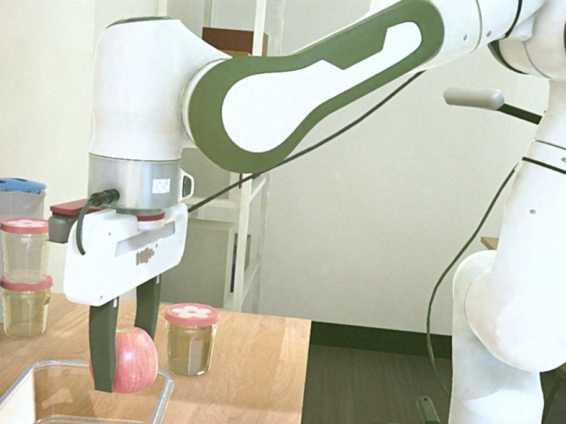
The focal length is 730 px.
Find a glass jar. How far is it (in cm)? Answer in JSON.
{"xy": [197, 352], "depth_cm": 112.0}
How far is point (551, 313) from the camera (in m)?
0.770
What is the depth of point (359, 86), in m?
0.652
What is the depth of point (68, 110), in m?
1.821
